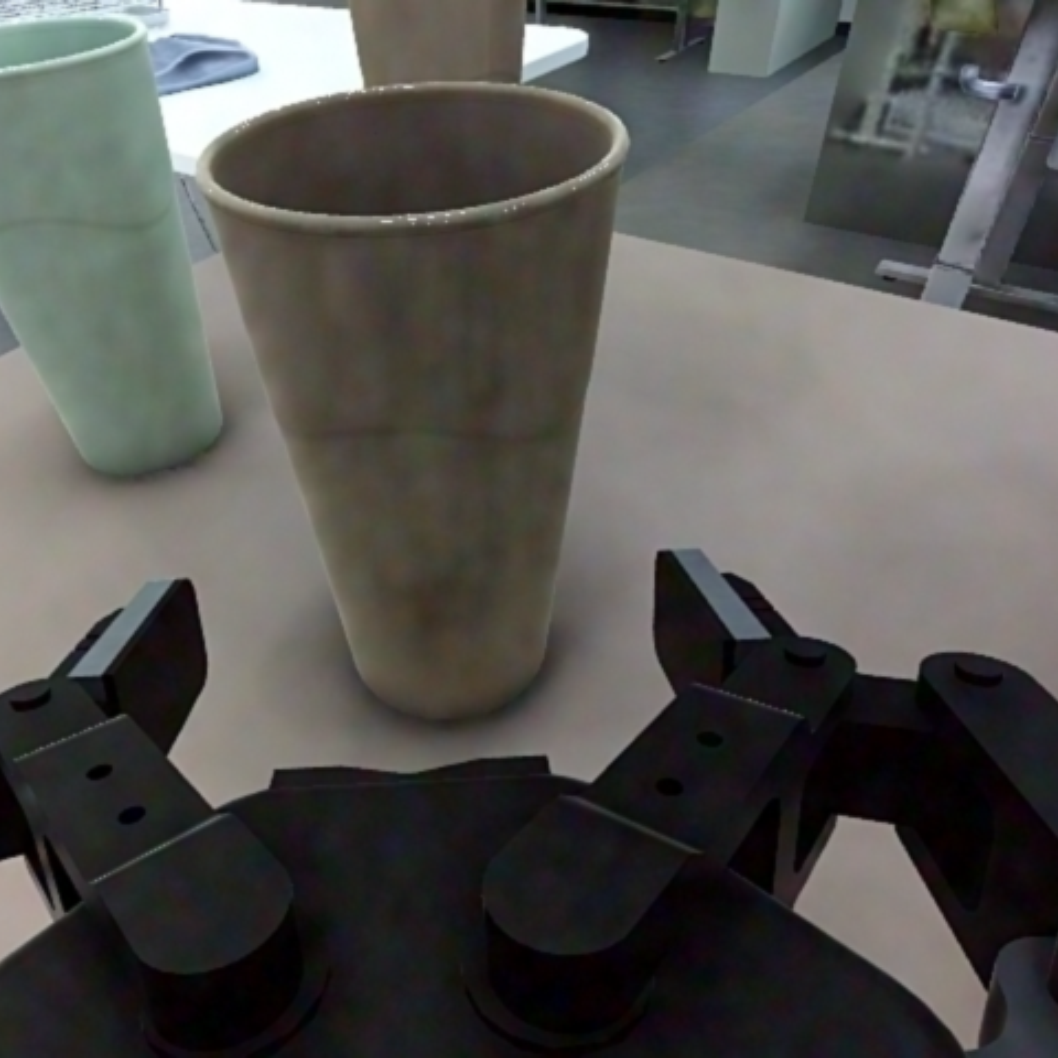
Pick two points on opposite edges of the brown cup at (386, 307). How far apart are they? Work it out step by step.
Physical size ~ 13.7 cm
Opposite edges: (338, 610), (423, 83)
Size in pixels = sqrt((423 - 338)**2 + (610 - 83)**2) = 534 px
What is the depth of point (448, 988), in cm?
6.2
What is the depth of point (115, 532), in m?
0.325
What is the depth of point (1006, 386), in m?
0.363
